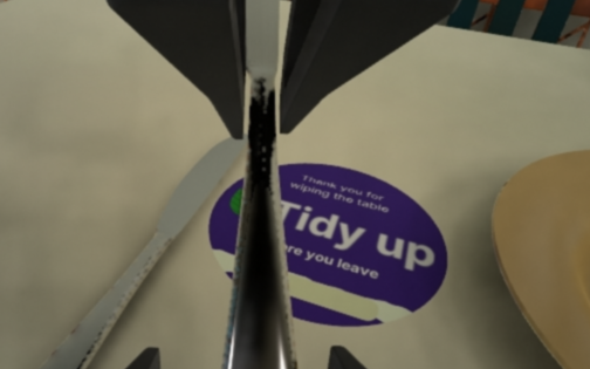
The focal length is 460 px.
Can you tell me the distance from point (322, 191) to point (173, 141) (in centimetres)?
10.2

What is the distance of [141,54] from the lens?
1.319 feet

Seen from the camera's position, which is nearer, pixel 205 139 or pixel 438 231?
pixel 438 231

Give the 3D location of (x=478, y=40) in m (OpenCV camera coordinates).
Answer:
(0.188, -0.149, 0.514)

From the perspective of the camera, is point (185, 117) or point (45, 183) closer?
point (45, 183)

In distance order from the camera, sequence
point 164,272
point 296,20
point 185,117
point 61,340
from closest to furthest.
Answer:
point 296,20
point 61,340
point 164,272
point 185,117

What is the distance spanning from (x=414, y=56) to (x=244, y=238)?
0.384m

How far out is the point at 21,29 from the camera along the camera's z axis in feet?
1.386

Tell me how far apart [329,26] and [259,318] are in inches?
2.61

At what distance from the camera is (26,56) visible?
375 millimetres

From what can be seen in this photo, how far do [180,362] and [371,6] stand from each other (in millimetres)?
145

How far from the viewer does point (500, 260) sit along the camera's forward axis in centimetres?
19.8

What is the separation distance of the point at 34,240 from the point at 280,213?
149 millimetres

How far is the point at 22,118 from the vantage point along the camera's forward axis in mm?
297

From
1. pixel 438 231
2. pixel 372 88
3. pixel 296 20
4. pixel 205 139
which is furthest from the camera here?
pixel 372 88

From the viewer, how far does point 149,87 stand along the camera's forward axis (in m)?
0.353

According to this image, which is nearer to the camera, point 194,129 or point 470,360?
point 470,360

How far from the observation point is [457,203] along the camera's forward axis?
275mm

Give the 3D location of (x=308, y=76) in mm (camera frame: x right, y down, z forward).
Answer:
(3, -23, 104)

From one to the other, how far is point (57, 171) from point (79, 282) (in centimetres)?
9.0

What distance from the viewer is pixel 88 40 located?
417 mm

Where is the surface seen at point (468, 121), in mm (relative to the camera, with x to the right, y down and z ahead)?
(126, -46, 360)

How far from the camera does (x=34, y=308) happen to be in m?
0.180
